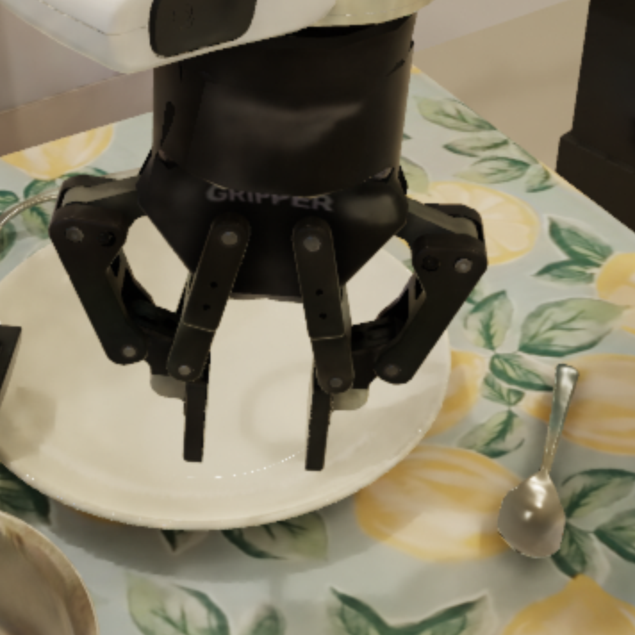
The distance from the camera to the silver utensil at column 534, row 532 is 61.7cm.
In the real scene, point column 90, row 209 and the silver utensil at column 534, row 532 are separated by 25.9cm, point to point.
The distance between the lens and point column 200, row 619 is 58.3cm.
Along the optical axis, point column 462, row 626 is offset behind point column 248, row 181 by 16.6cm.
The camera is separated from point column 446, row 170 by 83.0cm.
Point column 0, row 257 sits 76.1cm from the camera.
